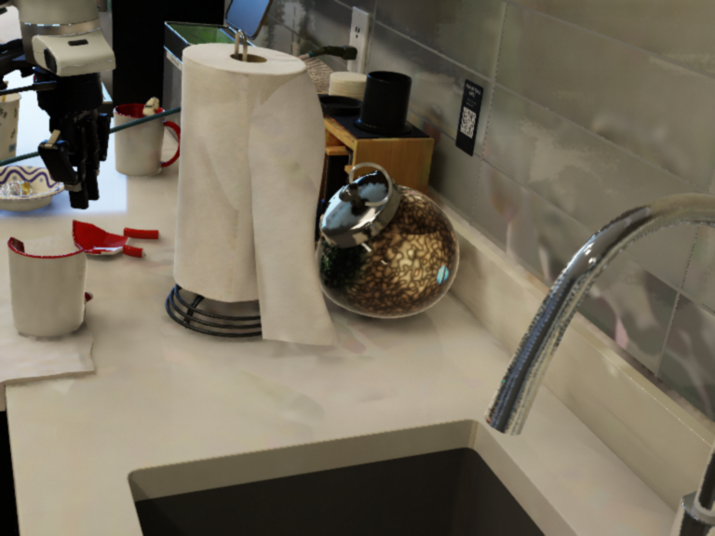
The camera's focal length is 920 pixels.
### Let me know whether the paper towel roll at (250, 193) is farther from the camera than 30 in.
yes

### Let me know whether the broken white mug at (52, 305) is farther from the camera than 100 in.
no

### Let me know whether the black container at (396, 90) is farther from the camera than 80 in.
no

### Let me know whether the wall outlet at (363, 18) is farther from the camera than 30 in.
yes

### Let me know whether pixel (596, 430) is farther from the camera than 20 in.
yes

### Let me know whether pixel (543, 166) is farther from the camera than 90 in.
no

